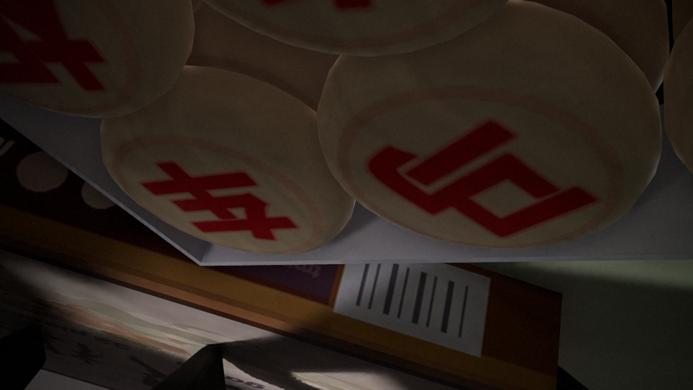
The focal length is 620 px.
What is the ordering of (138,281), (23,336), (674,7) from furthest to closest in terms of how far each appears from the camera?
(23,336) → (138,281) → (674,7)

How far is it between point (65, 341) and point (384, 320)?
85 millimetres

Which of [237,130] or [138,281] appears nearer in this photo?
[237,130]

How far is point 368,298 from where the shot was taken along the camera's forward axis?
0.094m

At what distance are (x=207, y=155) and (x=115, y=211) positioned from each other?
43 mm

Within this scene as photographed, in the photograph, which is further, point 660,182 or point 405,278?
point 405,278

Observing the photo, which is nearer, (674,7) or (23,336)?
(674,7)

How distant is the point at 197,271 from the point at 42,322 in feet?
0.191

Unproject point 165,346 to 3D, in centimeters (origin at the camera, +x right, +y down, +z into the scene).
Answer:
(-3.5, 2.9, 12.1)

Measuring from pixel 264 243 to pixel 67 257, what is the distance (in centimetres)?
3.7

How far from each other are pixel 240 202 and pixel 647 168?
3.6 centimetres

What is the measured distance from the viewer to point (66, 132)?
0.064 meters

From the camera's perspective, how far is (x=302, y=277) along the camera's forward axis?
0.093 m

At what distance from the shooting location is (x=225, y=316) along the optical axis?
9.4 cm

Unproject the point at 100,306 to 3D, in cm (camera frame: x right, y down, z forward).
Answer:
(-4.2, 1.9, 10.6)

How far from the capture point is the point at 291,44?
0.042 meters

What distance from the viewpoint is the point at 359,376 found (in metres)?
0.105

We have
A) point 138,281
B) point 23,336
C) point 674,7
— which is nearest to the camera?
point 674,7

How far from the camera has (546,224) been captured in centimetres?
5.2

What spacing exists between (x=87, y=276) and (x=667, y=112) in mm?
82

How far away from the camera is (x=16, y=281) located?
0.105 meters

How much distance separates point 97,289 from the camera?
0.321 ft

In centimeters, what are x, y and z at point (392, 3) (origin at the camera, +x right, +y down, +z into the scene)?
(0.3, -1.1, 3.5)
